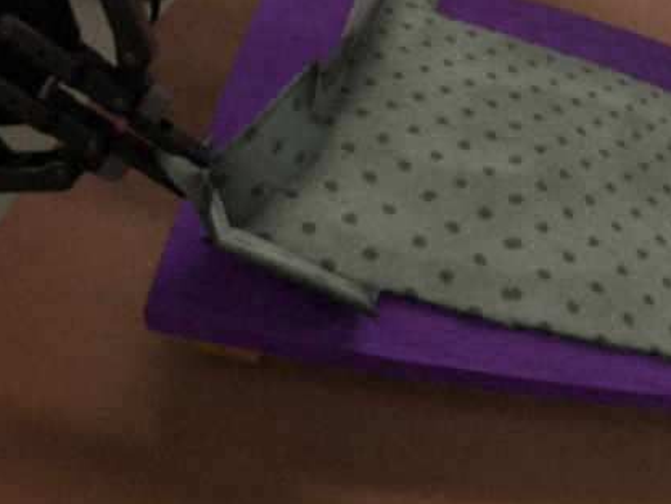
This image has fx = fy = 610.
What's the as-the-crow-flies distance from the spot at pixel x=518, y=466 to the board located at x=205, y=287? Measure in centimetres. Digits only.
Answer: 21.9
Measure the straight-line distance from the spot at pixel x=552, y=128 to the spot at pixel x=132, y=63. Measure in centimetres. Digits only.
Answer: 31.1
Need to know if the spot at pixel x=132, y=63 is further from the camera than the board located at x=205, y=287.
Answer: nope
